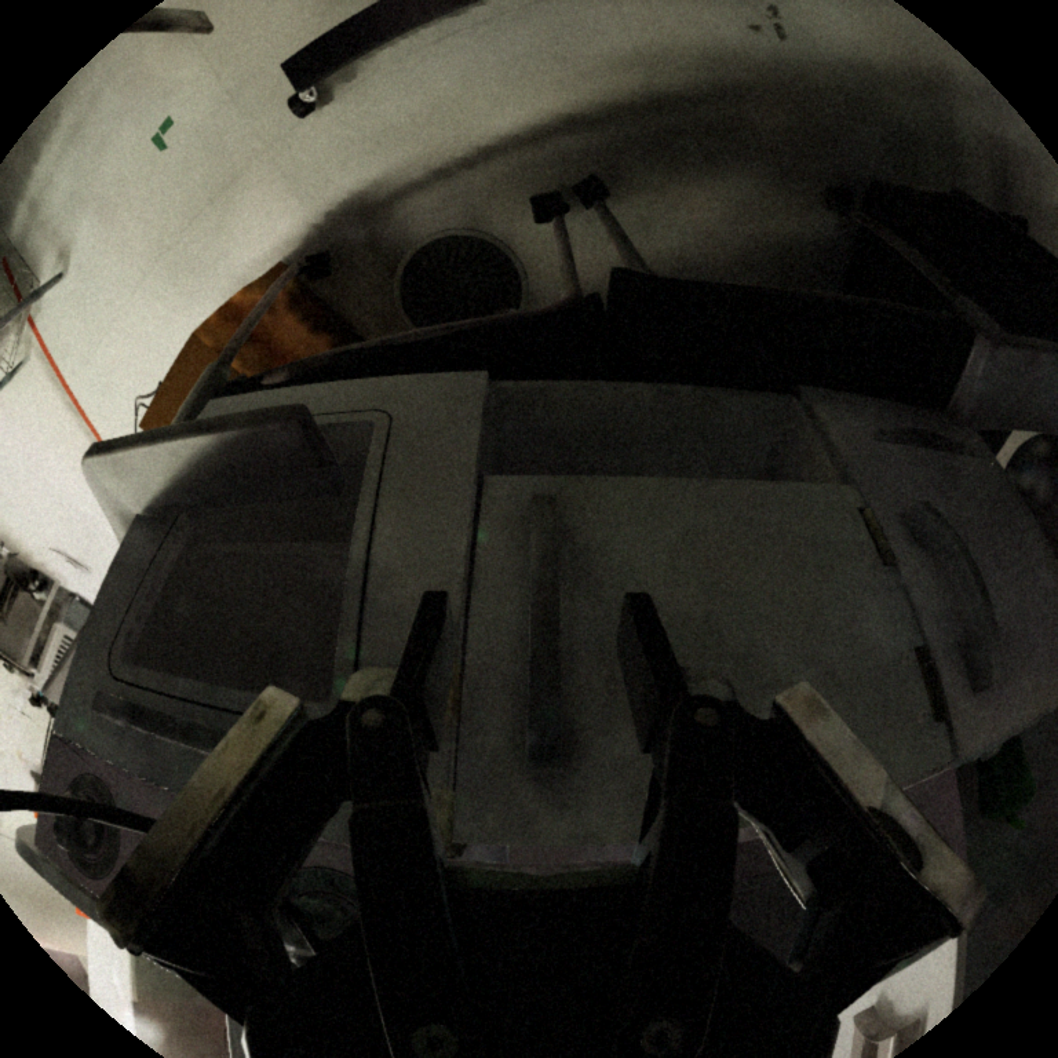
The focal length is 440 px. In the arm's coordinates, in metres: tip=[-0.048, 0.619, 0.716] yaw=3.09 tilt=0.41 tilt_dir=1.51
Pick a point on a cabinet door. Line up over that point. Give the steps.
Cabinet door: pixel (958, 504)
Going straight down, the gripper lands at: (532, 186)
Error right in the picture ~ 0.322 m
Error up in the picture ~ -0.055 m
Picture right, in the arm's axes = (cos(yaw), sin(yaw)) = (cos(3.09), sin(3.09)) = (-0.999, 0.052)
Picture up, in the arm's axes = (-sin(yaw), cos(yaw)) = (-0.052, -0.999)
Move = error right * picture right + error up * picture up = 0.322 * (-0.999, 0.052) + (-0.055) * (-0.052, -0.999) = (-0.319, 0.072) m
New position = tip + move = (-0.048, 0.619) + (-0.319, 0.072) = (-0.367, 0.691) m
Length of the move = sqrt((-0.319)**2 + 0.072**2) = 0.327 m
Lined up before moving (within 0.02 m)? 0.327 >= 0.02, so no
